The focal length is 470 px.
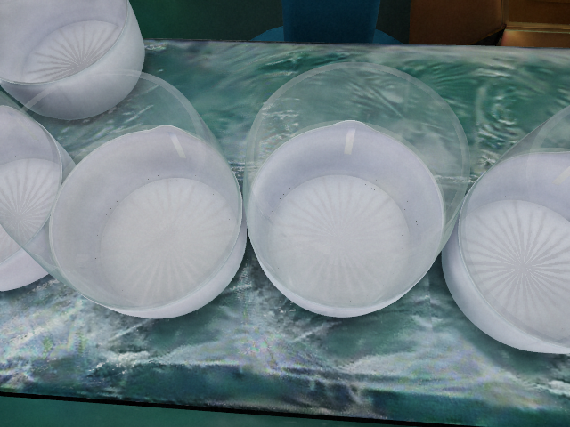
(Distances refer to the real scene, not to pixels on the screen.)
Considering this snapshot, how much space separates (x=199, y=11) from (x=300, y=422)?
1.453m

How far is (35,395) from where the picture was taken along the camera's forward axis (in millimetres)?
427

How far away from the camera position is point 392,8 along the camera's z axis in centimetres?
151.5

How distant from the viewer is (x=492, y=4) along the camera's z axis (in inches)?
32.43

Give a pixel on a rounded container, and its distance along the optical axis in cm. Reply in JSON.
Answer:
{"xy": [91, 206], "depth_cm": 38.1}

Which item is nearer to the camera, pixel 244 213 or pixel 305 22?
pixel 244 213

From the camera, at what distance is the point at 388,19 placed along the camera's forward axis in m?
1.500

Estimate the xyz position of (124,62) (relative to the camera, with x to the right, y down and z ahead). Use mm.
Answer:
(-166, -156, 481)

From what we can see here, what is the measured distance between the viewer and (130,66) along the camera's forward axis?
1.621ft

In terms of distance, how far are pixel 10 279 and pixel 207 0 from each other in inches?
54.63

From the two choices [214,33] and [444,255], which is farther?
[214,33]

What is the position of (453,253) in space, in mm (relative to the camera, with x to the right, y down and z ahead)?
(139, 33, 383)

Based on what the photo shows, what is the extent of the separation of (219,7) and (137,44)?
3.819ft

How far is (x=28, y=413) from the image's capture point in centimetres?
41.7

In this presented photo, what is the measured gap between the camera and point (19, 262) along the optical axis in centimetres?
39.3

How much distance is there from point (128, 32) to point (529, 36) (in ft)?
2.174

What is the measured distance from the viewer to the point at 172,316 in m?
0.408
